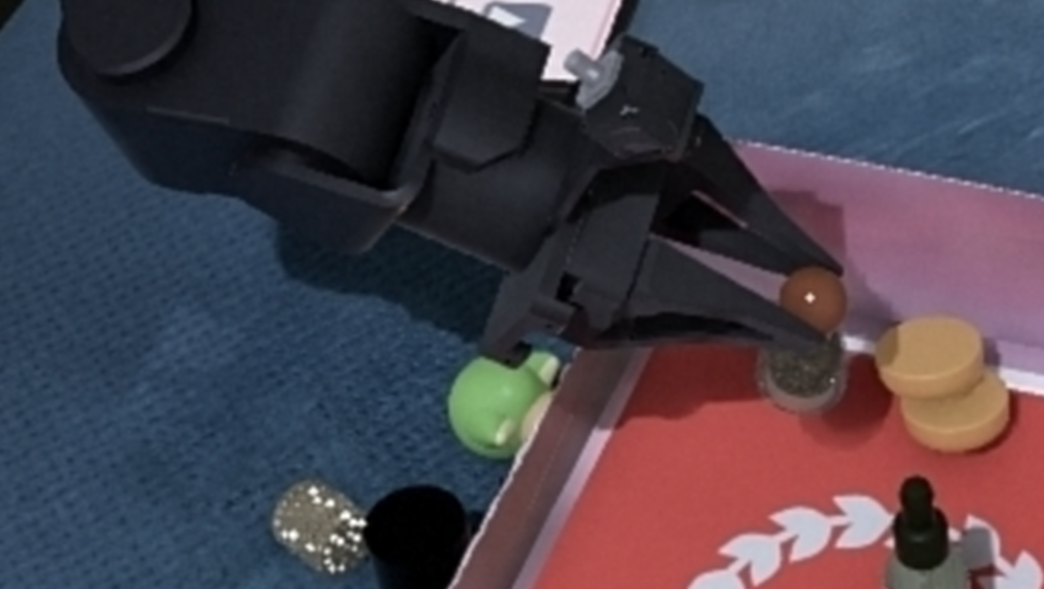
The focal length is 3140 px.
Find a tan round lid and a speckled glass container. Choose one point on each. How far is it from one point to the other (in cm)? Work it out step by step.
Tan round lid: pixel (940, 342), depth: about 112.0 cm
Speckled glass container: pixel (797, 383), depth: about 105.3 cm
Offset in the image plane: about 5.5 cm
Depth offset = 112.0 - 105.3 = 6.7 cm
Total distance = sqrt(offset in the image plane^2 + depth offset^2) = sqrt(5.5^2 + 6.7^2) = 8.7 cm
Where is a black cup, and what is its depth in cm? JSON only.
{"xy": [415, 571], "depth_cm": 105.3}
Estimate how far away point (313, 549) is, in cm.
109.7
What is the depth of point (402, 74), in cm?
100.4
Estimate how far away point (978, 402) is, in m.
1.110
